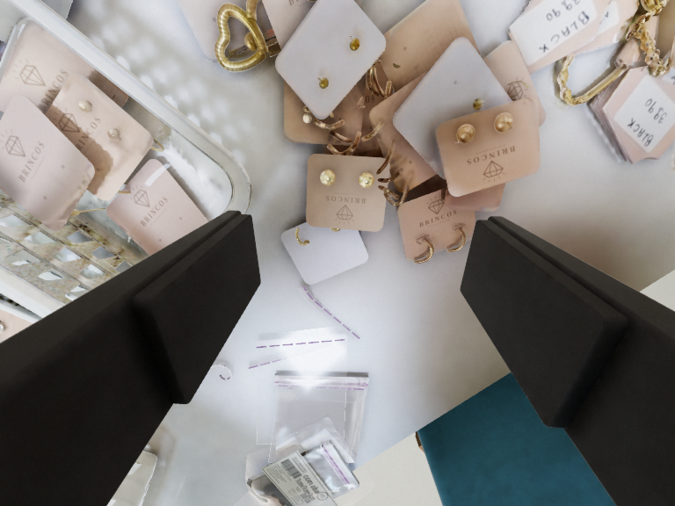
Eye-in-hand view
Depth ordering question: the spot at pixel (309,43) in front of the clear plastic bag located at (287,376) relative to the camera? Yes
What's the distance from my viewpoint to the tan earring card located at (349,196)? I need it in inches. Approx. 6.6in
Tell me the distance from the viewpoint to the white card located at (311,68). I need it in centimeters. Approx. 14.0cm
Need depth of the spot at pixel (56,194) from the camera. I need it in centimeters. Approx. 14.1cm
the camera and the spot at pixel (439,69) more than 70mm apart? Yes
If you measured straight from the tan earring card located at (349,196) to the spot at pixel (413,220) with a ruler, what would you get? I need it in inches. Approx. 1.7in
